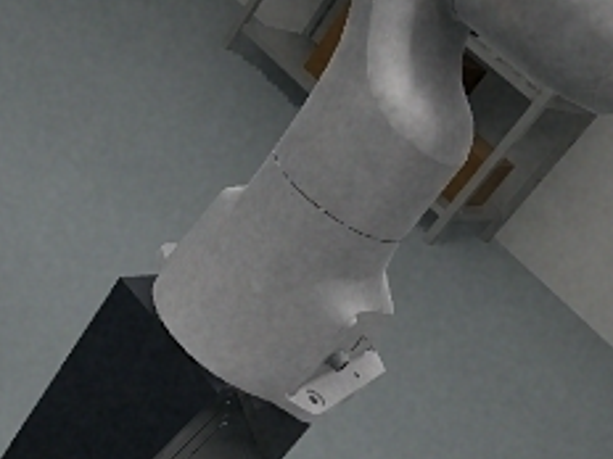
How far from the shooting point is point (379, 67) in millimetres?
753

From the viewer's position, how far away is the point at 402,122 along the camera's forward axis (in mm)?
752

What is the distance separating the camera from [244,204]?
2.676 feet

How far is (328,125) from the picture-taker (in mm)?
770
